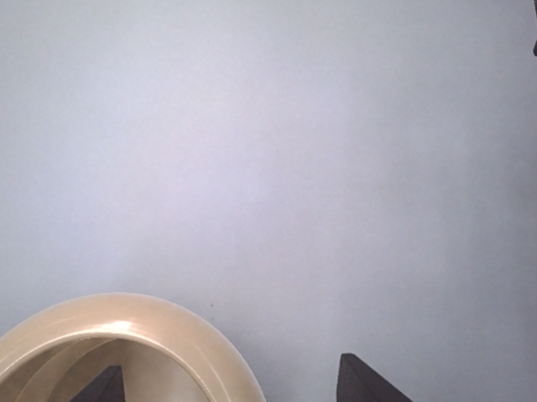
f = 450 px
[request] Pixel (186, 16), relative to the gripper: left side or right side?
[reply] left
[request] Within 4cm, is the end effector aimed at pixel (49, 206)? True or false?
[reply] false
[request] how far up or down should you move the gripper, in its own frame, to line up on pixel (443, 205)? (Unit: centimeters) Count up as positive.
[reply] -1.7
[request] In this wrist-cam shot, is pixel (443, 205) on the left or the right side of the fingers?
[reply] right
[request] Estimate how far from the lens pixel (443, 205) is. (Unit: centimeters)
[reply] 25.0
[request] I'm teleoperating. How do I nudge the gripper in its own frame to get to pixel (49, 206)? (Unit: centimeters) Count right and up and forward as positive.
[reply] -9.9, -1.8, 14.7
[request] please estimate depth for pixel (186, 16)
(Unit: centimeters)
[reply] 29.3
